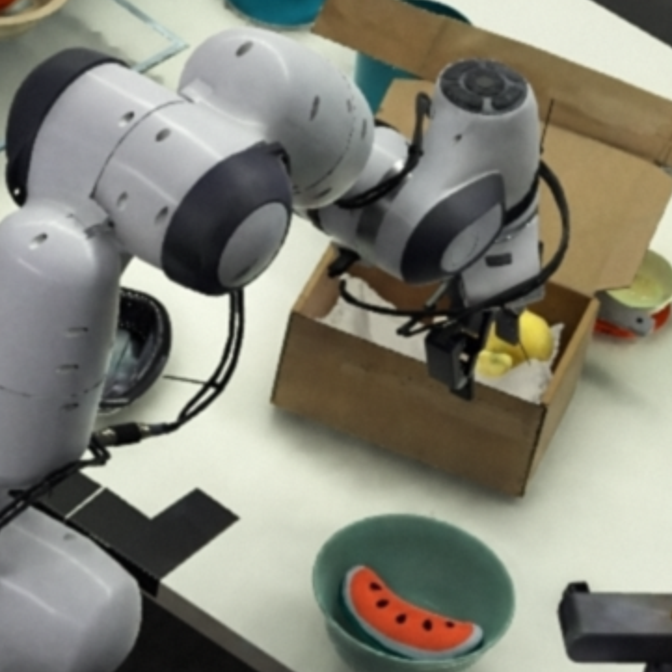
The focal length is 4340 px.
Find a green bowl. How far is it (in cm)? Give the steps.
Position in the image: (481, 596)
Edges: (340, 529), (475, 664)
Apparent size = √((475 − 340)² + (664 − 529)²) = 191 px
Real size ≈ 16.4 cm
Distance from the camera = focal length × real size / apparent size = 4340 × 16.4 / 191 = 372.6 cm
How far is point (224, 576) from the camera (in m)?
3.621
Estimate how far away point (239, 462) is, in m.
3.717
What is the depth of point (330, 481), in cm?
371.8
